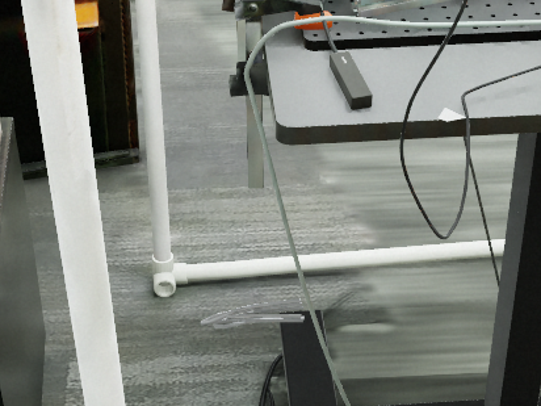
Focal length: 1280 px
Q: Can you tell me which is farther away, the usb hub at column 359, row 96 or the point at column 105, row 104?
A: Farther: the point at column 105, row 104
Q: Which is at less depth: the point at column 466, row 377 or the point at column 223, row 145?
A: It's the point at column 466, row 377.
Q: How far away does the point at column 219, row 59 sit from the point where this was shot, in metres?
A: Roughly 3.14 metres from the viewpoint.
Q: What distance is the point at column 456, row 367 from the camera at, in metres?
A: 2.28 metres, roughly.
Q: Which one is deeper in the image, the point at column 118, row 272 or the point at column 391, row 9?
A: The point at column 118, row 272 is the farther one.
